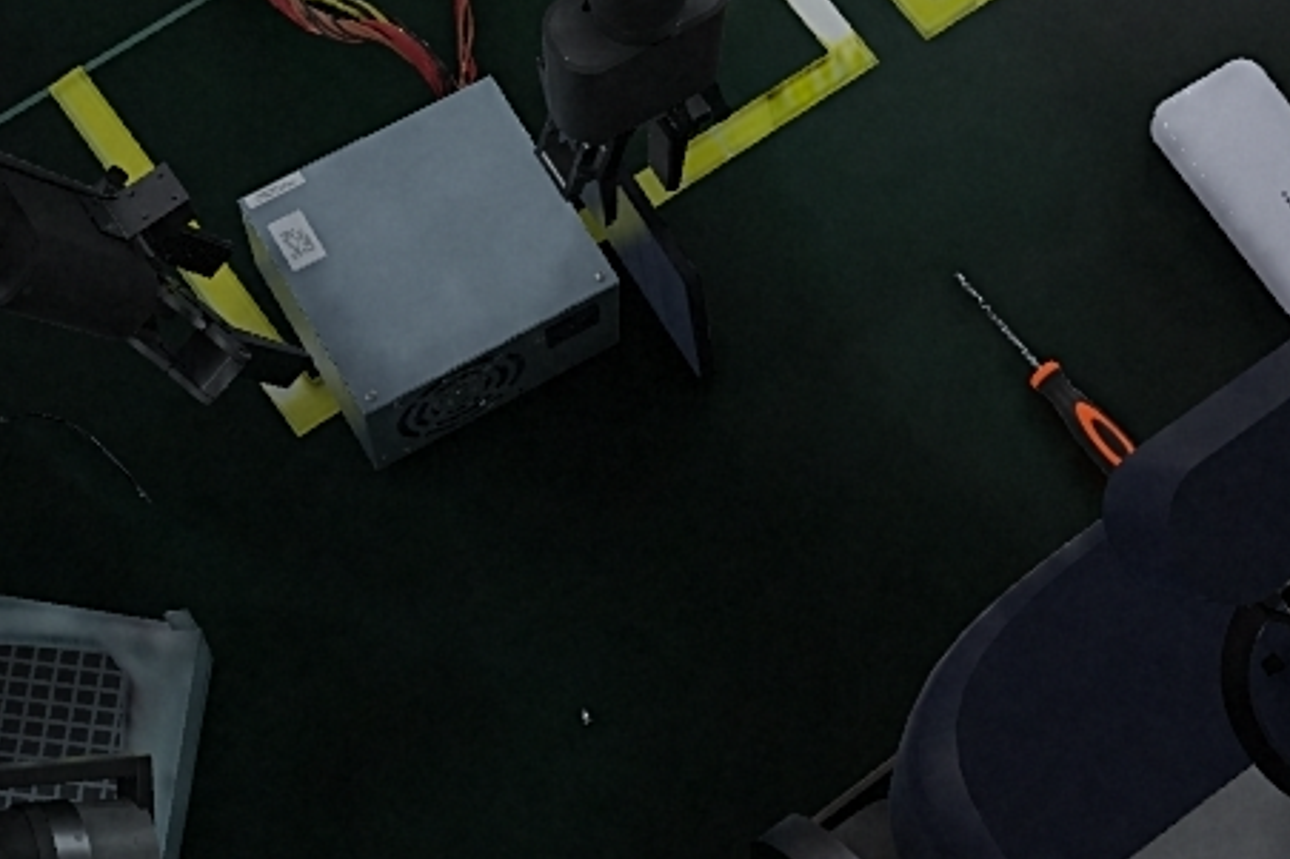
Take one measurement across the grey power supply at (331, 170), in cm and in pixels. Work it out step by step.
Actual size ≈ 15.4 cm
Opposite edges: (244, 222), (493, 77)
Apparent size = √((493 − 244)² + (222 − 77)²) = 288 px
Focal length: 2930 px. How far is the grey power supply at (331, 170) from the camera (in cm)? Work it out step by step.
Distance = focal length × actual size / apparent size = 2930 × 15.4 / 288 = 156.7 cm
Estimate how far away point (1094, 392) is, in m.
1.642
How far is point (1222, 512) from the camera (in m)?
0.782
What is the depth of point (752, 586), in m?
1.577
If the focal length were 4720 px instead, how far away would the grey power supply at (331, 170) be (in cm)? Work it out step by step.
Distance = focal length × actual size / apparent size = 4720 × 15.4 / 288 = 252.4 cm
